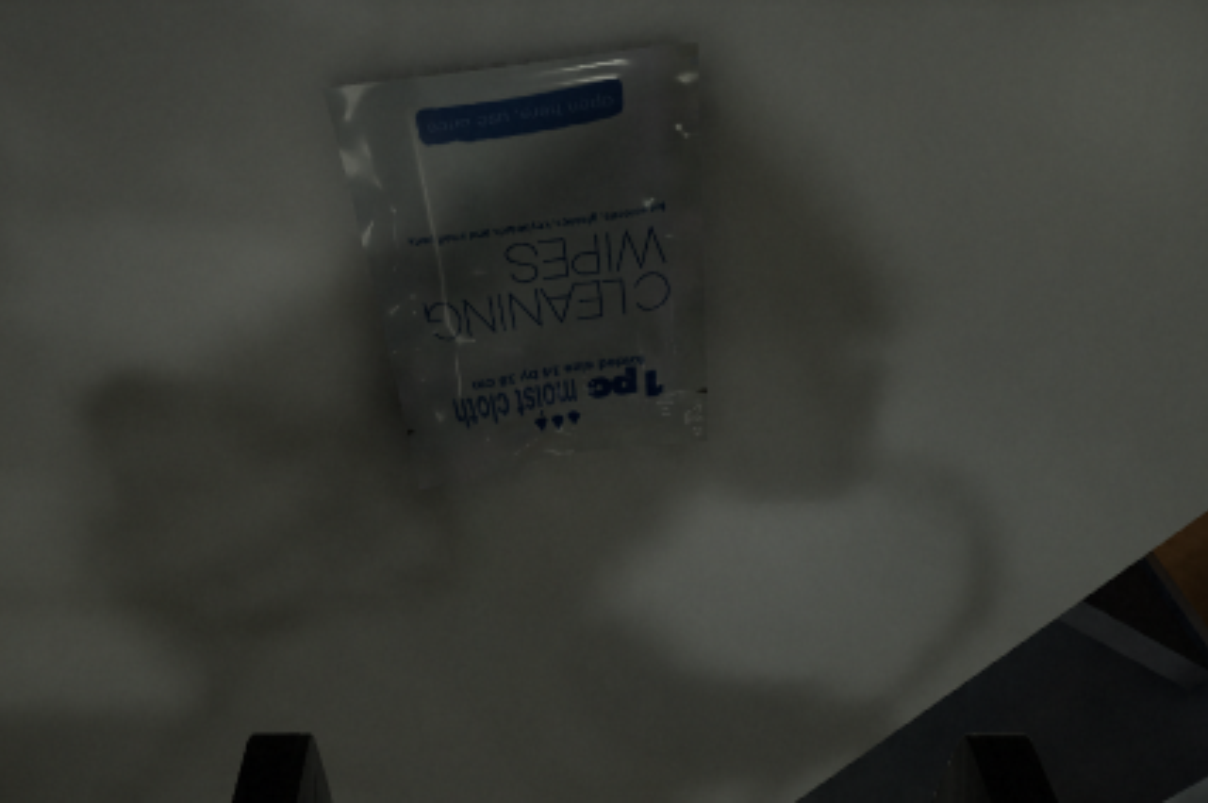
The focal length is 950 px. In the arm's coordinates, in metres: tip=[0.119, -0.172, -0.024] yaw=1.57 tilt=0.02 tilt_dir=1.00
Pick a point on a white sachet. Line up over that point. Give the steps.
White sachet: pixel (555, 213)
Going straight down, the gripper lands at: (594, 372)
Gap right in the picture ~ -0.008 m
Gap up in the picture ~ 0.033 m
Picture right, in the arm's axes = (cos(yaw), sin(yaw)) = (cos(1.57), sin(1.57)) = (0.001, 1.000)
Picture up, in the arm's axes = (-sin(yaw), cos(yaw)) = (-1.000, 0.001)
Move = gap right * picture right + gap up * picture up = -0.008 * (0.001, 1.000) + 0.033 * (-1.000, 0.001) = (-0.033, -0.008) m
New position = tip + move = (0.119, -0.172) + (-0.033, -0.008) = (0.086, -0.180) m
Distance to move = sqrt((-0.033)**2 + (-0.008)**2) = 0.034 m
Lined up before the move (within 0.02 m)? 0.034 >= 0.02, so no
